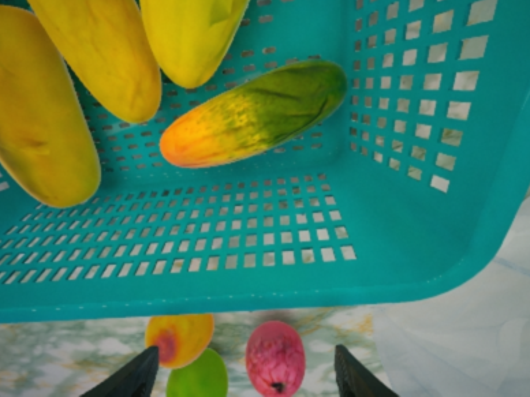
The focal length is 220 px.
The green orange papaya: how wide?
4.1cm
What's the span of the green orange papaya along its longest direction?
11.7cm
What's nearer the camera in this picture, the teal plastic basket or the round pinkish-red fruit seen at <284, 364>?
the teal plastic basket
